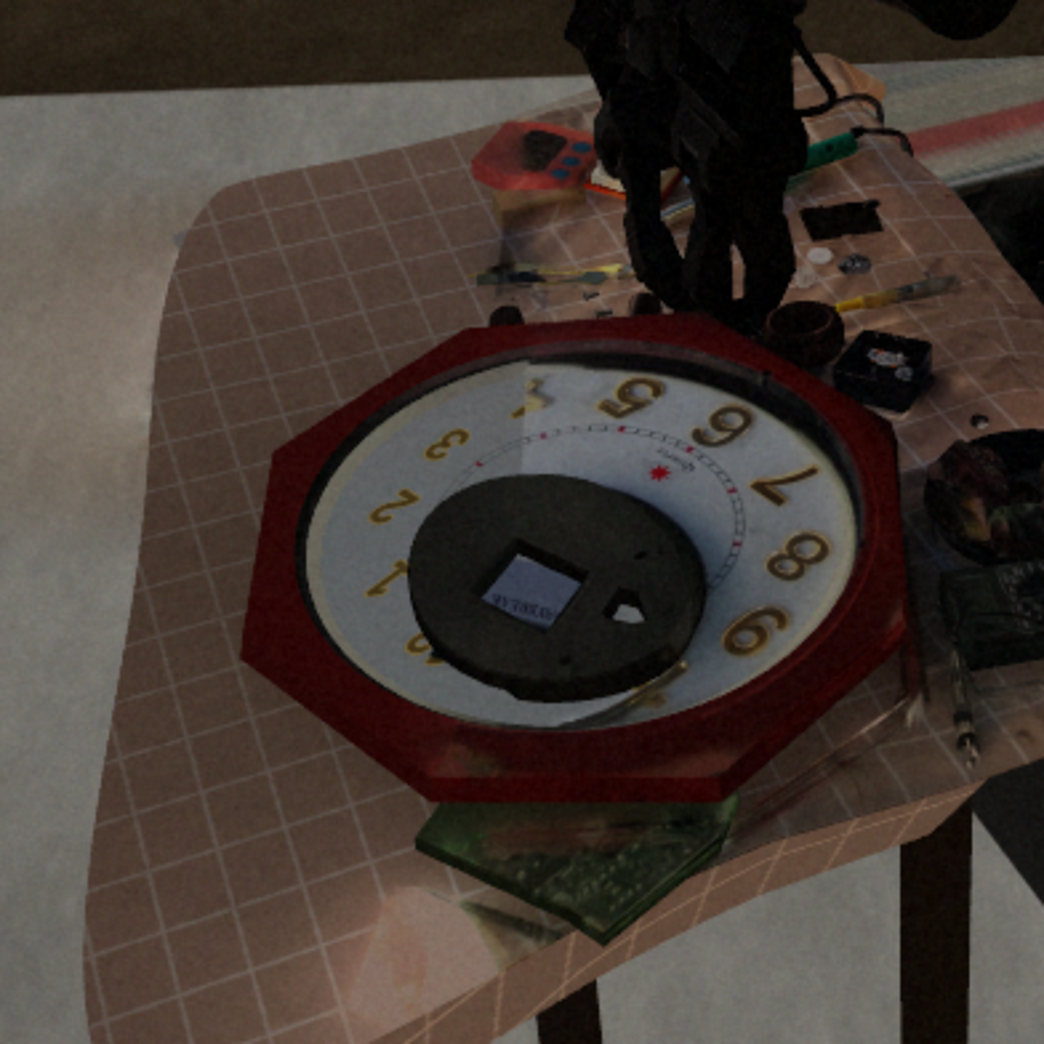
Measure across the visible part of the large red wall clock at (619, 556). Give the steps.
True size ~ 41.0 cm
Edges: (256, 556), (902, 556)
Size in pixels = 902 - 256 = 646 px
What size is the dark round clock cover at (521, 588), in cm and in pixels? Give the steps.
True size ~ 18.4 cm
Edges: (408, 588), (705, 588)
Size in pixels = 705 - 408 = 297 px
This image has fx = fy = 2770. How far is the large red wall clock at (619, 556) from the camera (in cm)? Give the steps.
Distance = focal length * true size / size in pixels = 2770 * 41.0 / 646 = 175.8 cm
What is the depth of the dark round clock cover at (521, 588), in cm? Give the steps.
Distance = focal length * true size / size in pixels = 2770 * 18.4 / 297 = 171.6 cm
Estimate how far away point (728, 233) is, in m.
1.964
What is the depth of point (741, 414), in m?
1.866
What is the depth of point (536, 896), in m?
1.568
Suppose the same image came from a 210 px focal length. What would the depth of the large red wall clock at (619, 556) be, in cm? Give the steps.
Distance = focal length * true size / size in pixels = 210 * 41.0 / 646 = 13.3 cm
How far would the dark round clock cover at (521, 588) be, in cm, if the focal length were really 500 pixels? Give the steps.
Distance = focal length * true size / size in pixels = 500 * 18.4 / 297 = 31.0 cm
